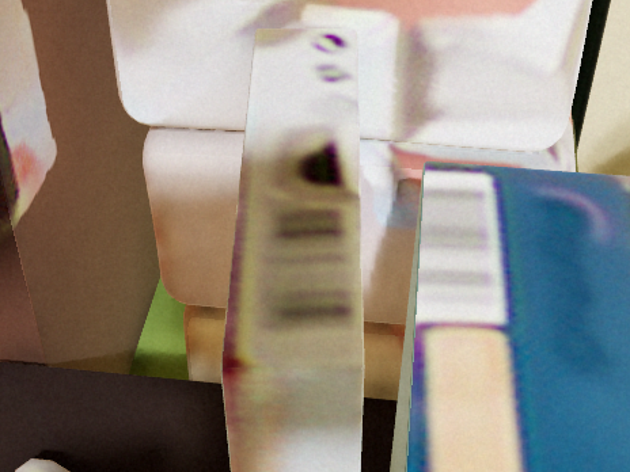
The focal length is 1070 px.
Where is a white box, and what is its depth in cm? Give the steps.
Location: (287, 209)
Endpoints: (230, 266), (362, 266)
Size in the image = 362 − 230 = 132 px
Physical size ≈ 1.9 cm
Depth = focal length × physical size ÷ size in the image = 1070 × 1.9 ÷ 132 = 15.4 cm
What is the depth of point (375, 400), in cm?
28.1
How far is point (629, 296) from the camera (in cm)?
17.5
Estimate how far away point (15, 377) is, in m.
0.284
